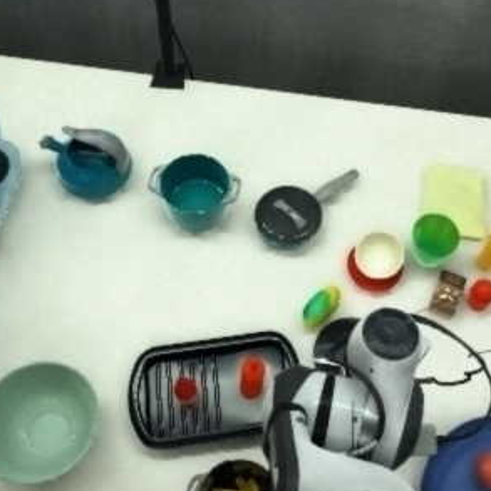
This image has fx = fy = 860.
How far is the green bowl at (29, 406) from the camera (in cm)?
116.6
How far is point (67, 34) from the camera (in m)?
1.90
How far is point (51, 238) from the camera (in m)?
1.42
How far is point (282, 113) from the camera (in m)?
1.59
